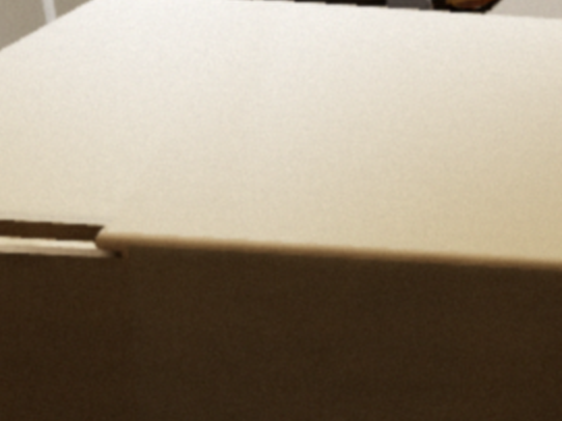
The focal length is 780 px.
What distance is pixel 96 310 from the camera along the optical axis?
106 mm

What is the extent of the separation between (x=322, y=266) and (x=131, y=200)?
0.030m

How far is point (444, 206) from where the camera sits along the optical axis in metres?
0.115

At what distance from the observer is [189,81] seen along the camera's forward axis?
17.6 cm

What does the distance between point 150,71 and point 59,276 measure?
0.087m

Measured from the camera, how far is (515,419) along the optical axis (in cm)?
10.7

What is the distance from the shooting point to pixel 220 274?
0.103 meters

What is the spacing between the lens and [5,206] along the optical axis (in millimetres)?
110

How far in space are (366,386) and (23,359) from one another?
48mm

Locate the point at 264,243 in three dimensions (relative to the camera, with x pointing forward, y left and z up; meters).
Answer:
(0.102, 0.002, -0.005)

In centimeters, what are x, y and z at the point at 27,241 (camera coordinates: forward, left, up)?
(35.6, 11.2, -1.5)

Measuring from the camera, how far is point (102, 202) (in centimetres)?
11.2

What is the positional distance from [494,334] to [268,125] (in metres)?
0.064

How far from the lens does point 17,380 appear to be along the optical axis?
0.110 m

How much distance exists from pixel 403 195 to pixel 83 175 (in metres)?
0.048

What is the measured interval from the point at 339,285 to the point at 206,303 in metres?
0.018

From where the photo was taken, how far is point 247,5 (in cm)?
27.1

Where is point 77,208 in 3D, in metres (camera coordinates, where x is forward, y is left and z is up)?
(0.110, 0.028, 0.000)
